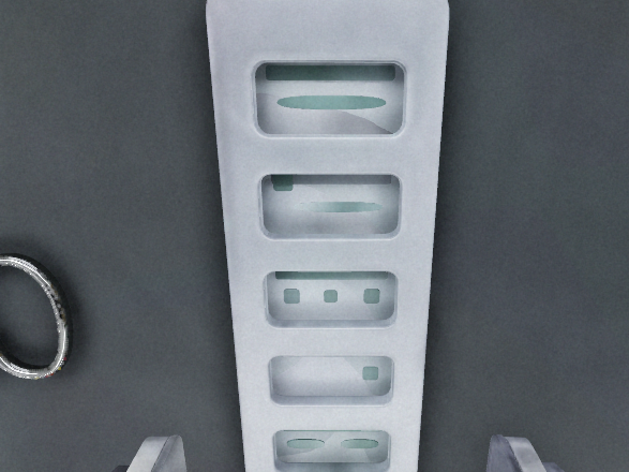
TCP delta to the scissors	2.9 inches left, 1.0 inches up and 0.8 inches forward.
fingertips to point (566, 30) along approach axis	0.9 inches.
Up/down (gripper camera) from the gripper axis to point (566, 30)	Up.
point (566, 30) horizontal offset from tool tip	2.1 inches right.
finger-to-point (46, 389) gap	3.6 inches.
